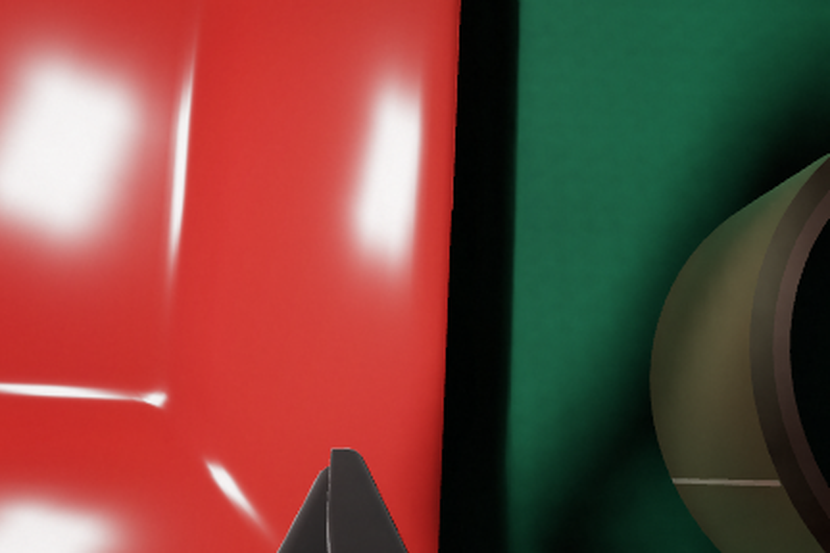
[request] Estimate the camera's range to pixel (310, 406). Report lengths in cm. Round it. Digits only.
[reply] 17
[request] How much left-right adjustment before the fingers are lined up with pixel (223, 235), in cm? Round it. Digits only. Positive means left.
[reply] 2
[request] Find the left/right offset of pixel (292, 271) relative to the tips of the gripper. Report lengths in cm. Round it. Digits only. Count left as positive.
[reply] 1
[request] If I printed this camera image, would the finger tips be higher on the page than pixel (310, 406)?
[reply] no
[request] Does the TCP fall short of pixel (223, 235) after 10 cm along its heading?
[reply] no
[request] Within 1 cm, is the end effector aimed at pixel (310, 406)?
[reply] no
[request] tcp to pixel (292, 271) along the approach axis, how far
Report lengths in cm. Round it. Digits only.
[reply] 6
